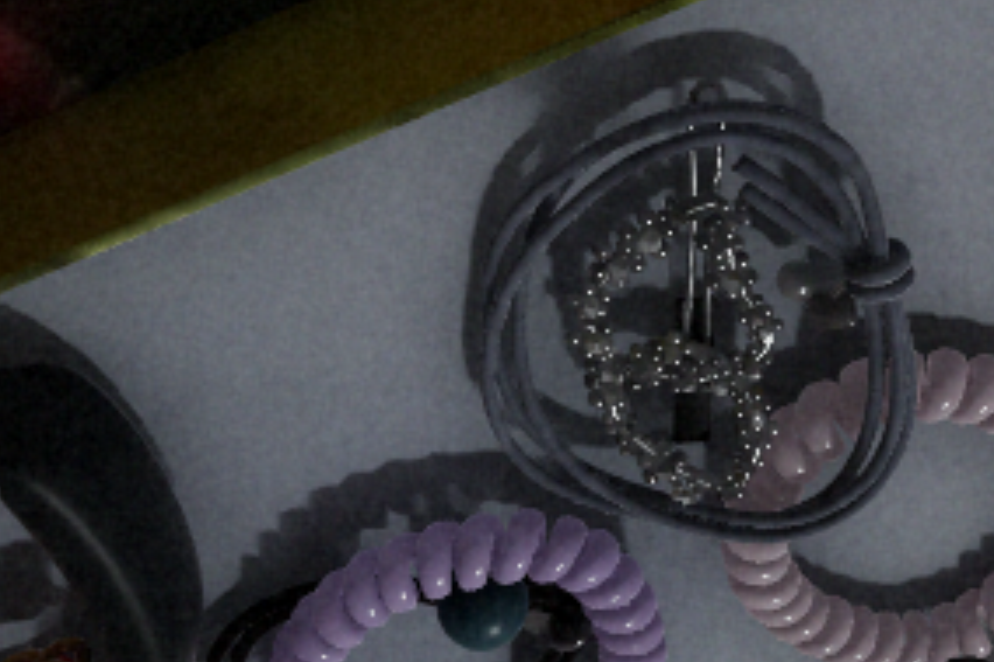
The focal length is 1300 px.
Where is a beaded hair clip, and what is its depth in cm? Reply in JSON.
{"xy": [684, 345], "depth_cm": 15.0}
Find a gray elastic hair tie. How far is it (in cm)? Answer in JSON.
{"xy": [869, 285], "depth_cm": 13.6}
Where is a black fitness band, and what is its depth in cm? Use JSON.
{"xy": [117, 576], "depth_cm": 14.5}
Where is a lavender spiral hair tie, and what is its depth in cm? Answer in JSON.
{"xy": [607, 604], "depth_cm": 16.6}
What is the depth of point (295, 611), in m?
0.167
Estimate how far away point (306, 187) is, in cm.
13.9
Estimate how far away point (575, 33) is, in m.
0.097
